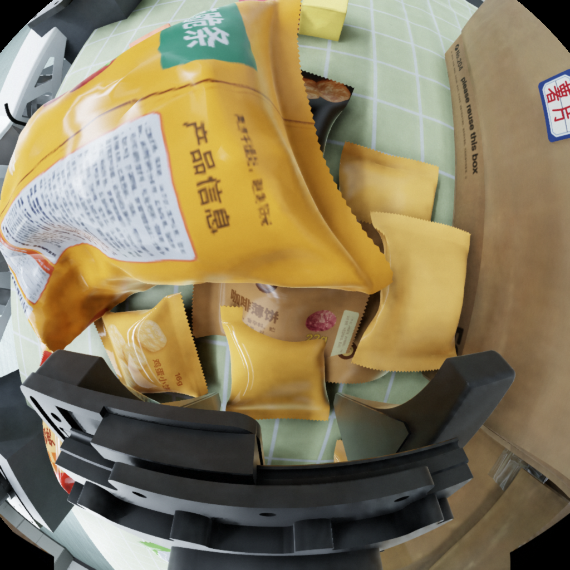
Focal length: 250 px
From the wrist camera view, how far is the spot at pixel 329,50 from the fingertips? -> Roughly 26.7 centimeters.
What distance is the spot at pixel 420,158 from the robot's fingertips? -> Roughly 19.6 centimeters.
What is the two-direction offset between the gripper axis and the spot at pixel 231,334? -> Left 2.5 centimeters / up 4.5 centimeters.
